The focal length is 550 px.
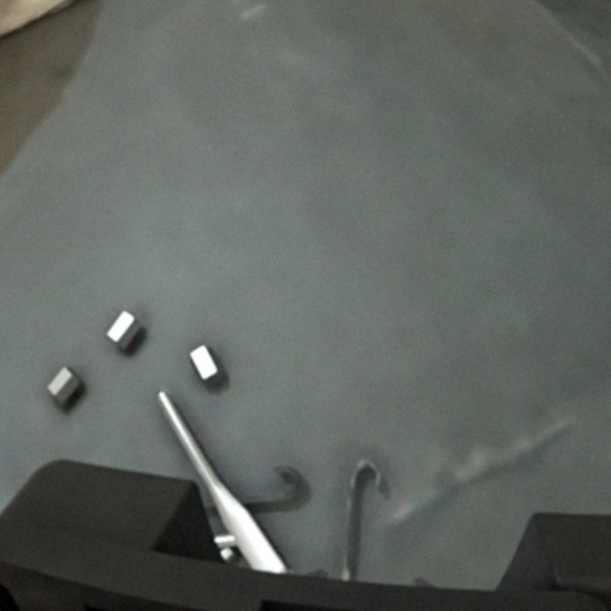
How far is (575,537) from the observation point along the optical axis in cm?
4.3

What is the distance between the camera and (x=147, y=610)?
0.038 m

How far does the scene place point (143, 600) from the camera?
0.037 metres

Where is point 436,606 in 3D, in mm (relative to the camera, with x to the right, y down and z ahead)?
(9, 23, 36)

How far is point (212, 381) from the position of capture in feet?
0.743

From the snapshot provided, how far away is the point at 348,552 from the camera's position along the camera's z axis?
18.7cm

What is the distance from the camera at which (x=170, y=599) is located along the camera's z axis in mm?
37

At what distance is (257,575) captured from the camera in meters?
0.040

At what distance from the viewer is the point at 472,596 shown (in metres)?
0.037

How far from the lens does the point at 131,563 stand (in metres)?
0.041
